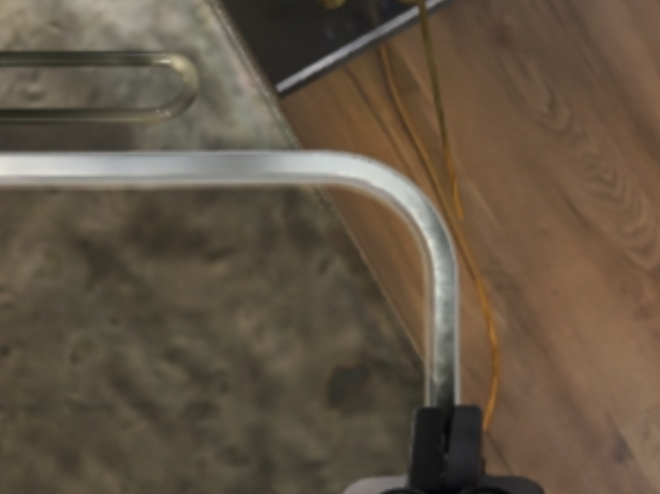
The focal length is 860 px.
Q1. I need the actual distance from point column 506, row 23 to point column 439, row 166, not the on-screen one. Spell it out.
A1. two hundred millimetres

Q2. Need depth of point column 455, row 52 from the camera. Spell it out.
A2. one thousand ninety-one millimetres

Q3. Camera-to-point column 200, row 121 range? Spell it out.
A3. two hundred twenty-seven millimetres

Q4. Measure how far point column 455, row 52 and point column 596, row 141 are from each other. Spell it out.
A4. two hundred nine millimetres

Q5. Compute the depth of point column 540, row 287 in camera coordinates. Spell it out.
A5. one thousand forty-four millimetres

